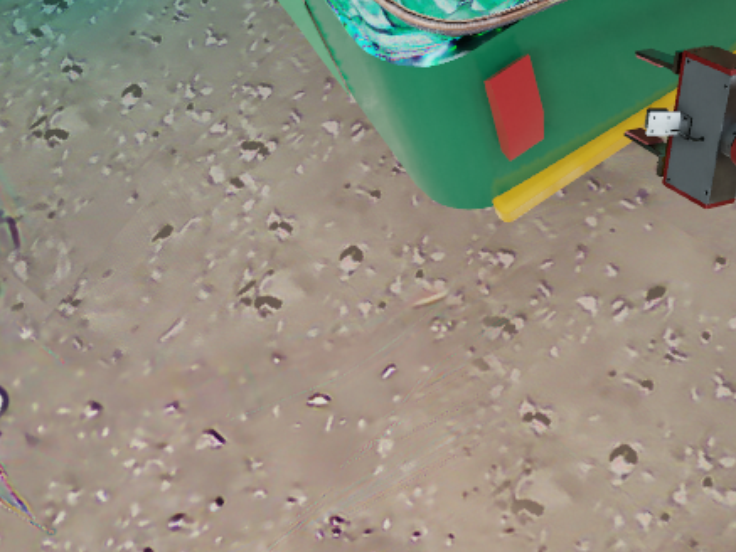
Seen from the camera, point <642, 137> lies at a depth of 1.33 m.
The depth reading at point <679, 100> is 1.24 m.
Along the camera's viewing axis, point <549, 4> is 1.58 m out.
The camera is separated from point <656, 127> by 1.24 m.
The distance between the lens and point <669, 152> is 1.27 m.
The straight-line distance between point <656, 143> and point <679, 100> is 0.09 m.
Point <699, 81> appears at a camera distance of 1.20 m.
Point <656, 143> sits 1.32 m from the camera.
